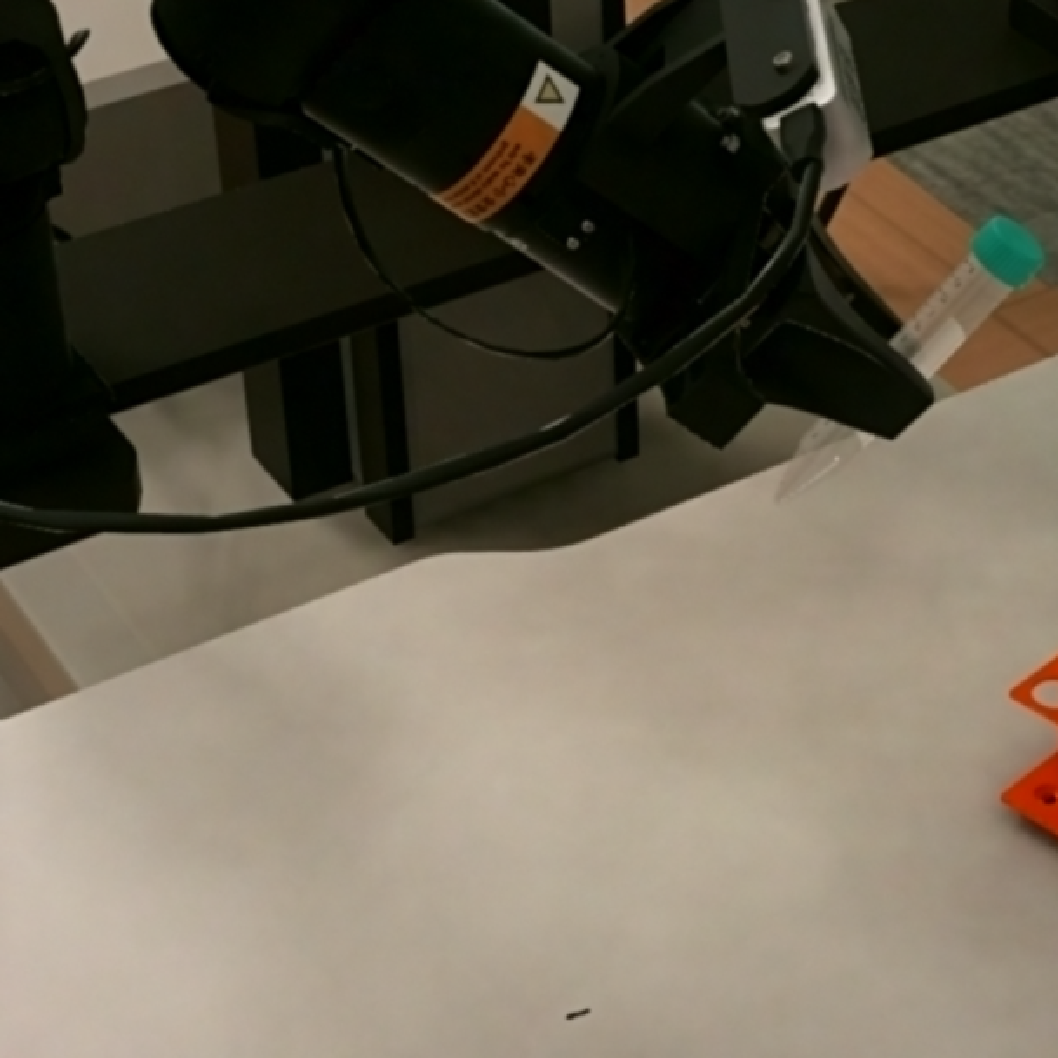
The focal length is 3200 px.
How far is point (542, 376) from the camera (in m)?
1.608
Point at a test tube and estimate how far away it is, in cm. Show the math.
Pixel: (935, 336)
Edges: (931, 297), (970, 334)
Size in pixels = sqrt((970 - 931)^2 + (334 - 297)^2) = 54 px
Real size ≈ 1.6 cm
Depth = focal length * real size / size in pixels = 3200 * 1.6 / 54 = 94.8 cm
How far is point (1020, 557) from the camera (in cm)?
127.8
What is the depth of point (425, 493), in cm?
160.4
